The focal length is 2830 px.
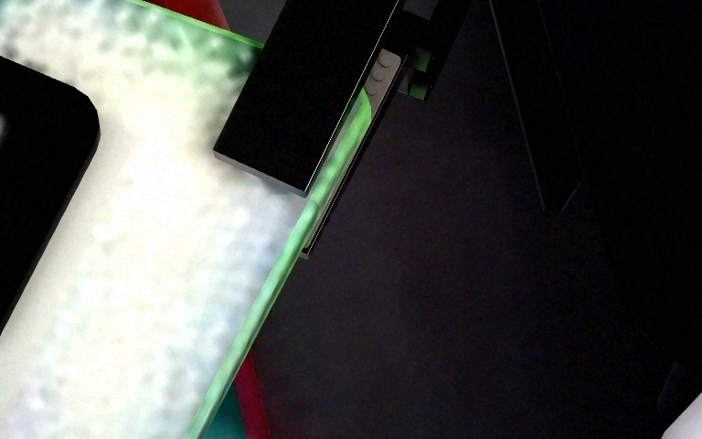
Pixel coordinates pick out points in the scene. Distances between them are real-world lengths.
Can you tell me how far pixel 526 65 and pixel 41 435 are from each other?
0.67 meters

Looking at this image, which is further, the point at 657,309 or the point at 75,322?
the point at 657,309

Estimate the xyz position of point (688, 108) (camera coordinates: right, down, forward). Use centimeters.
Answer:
(13.6, -4.5, 114.0)

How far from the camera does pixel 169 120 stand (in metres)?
0.65

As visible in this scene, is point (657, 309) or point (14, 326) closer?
point (14, 326)

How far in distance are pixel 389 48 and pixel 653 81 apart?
46.5 cm

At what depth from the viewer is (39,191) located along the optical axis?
63.6 cm

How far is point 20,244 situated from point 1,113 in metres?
0.03

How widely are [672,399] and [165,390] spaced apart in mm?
586

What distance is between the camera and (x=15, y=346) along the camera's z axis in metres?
0.63

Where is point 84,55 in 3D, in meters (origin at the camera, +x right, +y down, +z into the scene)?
(-0.062, -0.038, 0.657)

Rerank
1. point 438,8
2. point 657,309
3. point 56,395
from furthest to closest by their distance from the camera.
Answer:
1. point 657,309
2. point 438,8
3. point 56,395

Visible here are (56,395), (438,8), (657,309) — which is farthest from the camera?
(657,309)

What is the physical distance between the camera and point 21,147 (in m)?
0.64

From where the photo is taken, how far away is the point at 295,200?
646mm

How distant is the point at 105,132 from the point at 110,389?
6.1 centimetres

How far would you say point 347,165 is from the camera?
68.2cm

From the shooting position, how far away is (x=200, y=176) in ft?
2.12

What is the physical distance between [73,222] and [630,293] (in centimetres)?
50.3

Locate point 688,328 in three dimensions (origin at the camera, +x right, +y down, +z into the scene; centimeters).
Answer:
(13.3, 4.3, 111.0)

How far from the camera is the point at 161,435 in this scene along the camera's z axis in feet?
2.06

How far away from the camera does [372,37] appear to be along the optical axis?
2.099ft

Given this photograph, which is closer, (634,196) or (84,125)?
(84,125)
